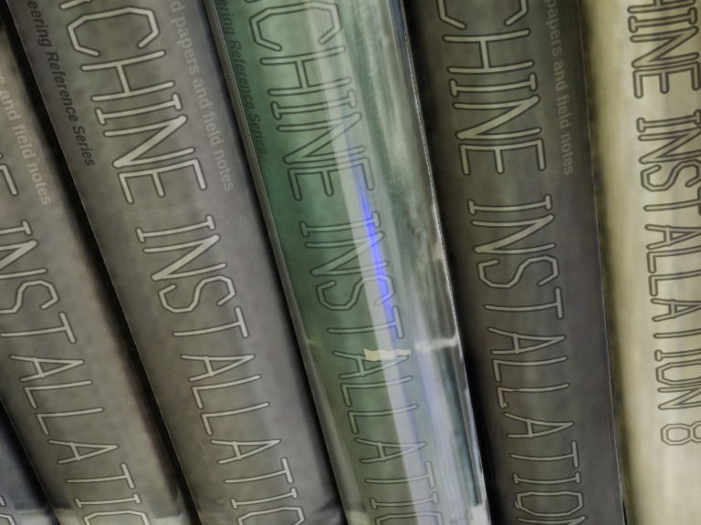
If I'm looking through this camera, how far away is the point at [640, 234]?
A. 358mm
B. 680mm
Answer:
A. 358mm
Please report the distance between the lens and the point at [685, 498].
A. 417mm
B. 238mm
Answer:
A. 417mm
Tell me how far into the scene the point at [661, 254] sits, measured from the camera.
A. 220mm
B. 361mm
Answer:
B. 361mm
